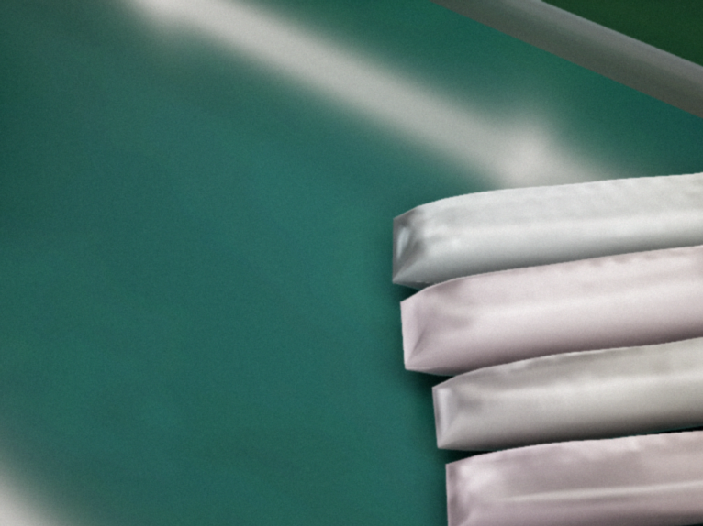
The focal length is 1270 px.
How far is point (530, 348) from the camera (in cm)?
26.6
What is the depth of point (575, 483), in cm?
24.3
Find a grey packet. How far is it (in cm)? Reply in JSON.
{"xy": [698, 398], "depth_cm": 25.2}
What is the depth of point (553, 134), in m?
0.329
